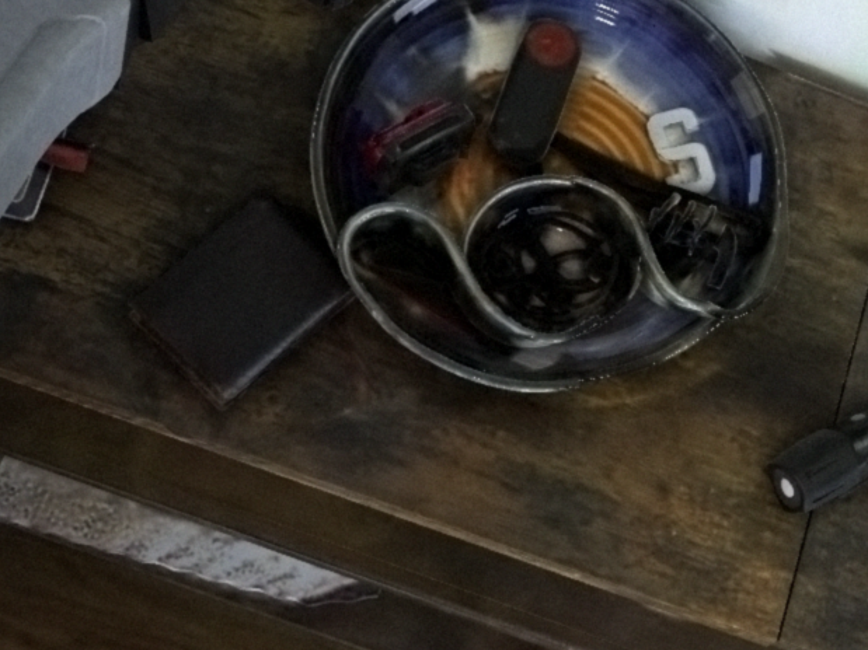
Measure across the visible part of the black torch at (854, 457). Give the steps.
Physical span ≈ 3.7 cm
Edges: (837, 423), (866, 481)
Apparent span = √((866 − 837)² + (481 − 423)²) = 65 px
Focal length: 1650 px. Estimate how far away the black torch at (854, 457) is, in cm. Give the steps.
Distance from the camera = focal length × physical span ÷ apparent span = 1650 × 3.7 ÷ 65 = 93.9 cm
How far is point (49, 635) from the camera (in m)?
1.522
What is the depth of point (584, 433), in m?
0.939
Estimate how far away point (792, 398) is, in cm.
97.8
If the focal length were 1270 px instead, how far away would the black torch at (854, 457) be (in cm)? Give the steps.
Distance from the camera = focal length × physical span ÷ apparent span = 1270 × 3.7 ÷ 65 = 72.3 cm
